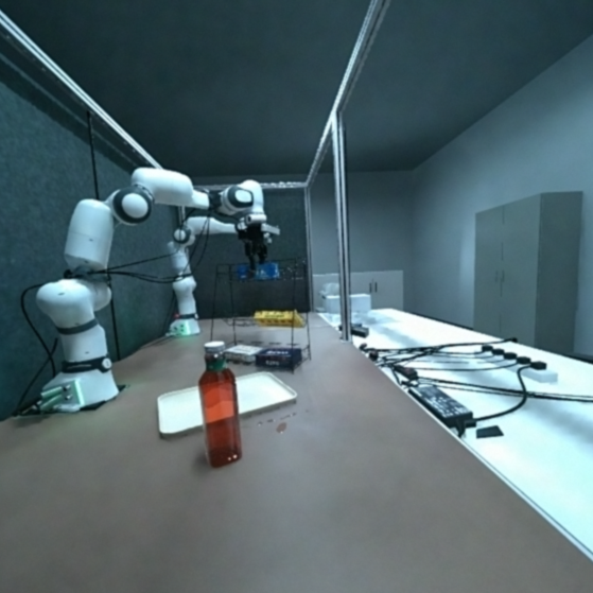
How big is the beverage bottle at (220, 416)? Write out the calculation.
Actual span ≈ 22.8 cm
Edges: (214, 352), (225, 465)
Span in the image = √((225 - 214)² + (465 - 352)²) = 114 px
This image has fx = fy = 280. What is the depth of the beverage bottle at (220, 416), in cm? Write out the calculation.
Depth = focal length · actual span / span in the image = 280 · 22.8 / 114 = 56.0 cm
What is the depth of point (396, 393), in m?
0.832
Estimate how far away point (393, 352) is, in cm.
125.3
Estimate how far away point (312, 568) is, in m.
0.353
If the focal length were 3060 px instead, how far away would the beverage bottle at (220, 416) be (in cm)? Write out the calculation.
Depth = focal length · actual span / span in the image = 3060 · 22.8 / 114 = 612.0 cm
